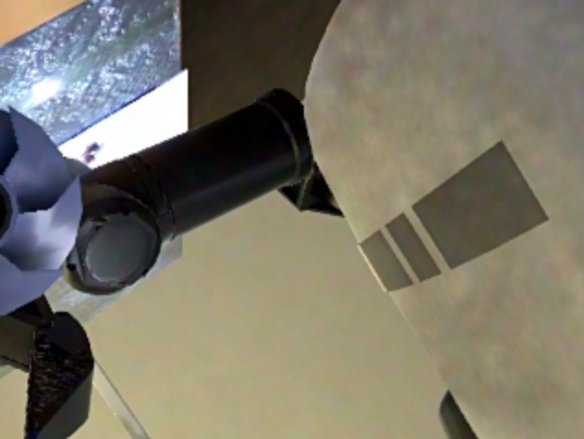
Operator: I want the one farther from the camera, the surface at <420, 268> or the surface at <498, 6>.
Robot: surface at <420, 268>
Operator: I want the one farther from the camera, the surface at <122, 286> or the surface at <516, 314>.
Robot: surface at <122, 286>
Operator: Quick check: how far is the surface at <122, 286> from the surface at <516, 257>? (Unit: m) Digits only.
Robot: 0.369
